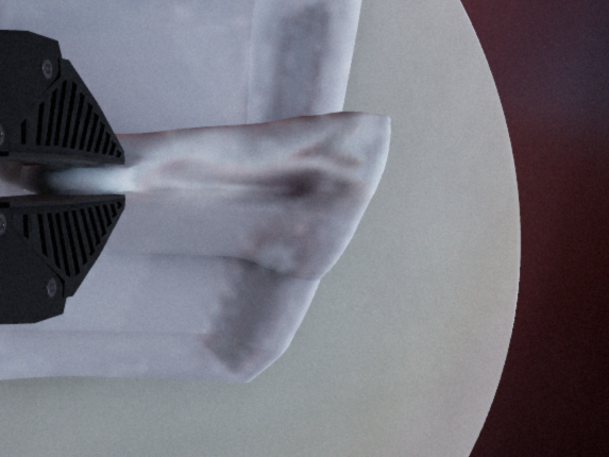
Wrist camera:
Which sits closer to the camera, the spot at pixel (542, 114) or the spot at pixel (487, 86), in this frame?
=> spot at pixel (487, 86)
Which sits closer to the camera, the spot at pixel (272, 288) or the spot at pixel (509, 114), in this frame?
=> spot at pixel (272, 288)
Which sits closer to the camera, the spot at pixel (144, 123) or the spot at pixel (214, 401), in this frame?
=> spot at pixel (144, 123)
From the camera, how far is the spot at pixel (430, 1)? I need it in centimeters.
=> 40.6
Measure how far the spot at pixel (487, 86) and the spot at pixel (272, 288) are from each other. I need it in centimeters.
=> 22.3
